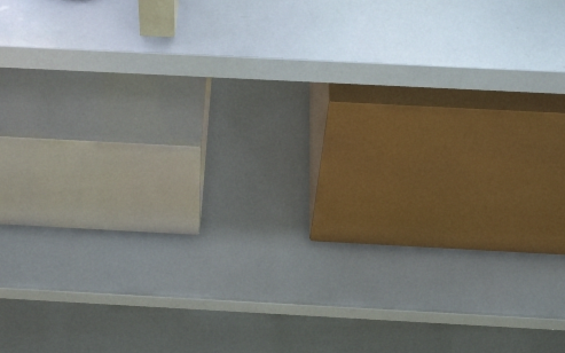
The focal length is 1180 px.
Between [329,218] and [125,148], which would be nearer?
[125,148]

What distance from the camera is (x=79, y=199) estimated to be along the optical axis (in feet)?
3.402

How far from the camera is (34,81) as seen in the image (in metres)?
1.022

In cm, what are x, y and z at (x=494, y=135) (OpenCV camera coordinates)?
(17.0, -3.2, 97.0)

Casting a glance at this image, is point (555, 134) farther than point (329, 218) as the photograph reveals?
No

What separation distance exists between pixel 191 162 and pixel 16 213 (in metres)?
0.179

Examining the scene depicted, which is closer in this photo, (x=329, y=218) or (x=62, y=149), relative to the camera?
(x=62, y=149)

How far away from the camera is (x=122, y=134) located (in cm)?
98.7

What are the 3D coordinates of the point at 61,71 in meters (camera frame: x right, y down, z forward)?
(-0.195, -0.093, 1.033)

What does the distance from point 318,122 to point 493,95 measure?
0.166 meters

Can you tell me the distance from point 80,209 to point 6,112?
4.44 inches

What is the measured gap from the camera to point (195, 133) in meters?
0.993

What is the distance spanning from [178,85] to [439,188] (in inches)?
9.54

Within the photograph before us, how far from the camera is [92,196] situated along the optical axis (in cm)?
103.3

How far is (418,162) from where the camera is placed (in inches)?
39.16

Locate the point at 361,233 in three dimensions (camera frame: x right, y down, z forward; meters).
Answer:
(0.071, 0.051, 1.066)

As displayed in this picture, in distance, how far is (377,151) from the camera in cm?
98.6

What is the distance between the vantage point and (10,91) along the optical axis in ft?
3.323

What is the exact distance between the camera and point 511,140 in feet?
3.195

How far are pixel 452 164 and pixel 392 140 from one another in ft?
0.192

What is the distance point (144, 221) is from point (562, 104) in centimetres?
37.2
